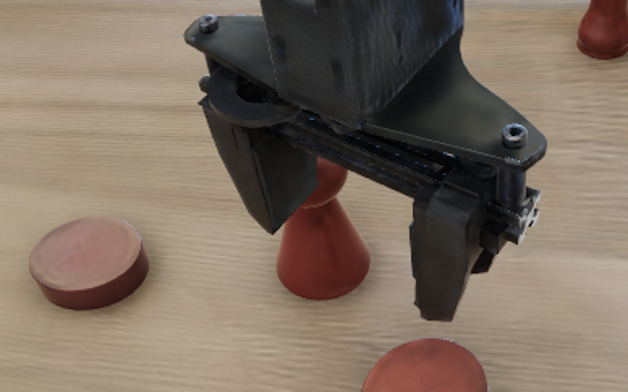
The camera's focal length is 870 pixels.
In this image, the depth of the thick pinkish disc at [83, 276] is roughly 348 mm.
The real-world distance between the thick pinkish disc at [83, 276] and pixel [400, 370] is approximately 143 mm.
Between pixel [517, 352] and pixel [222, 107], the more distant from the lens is pixel [517, 352].
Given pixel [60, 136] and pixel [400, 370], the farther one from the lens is pixel [60, 136].
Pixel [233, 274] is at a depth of 357 mm.
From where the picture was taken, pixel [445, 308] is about 231 mm away.
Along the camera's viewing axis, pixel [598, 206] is 360 mm out.
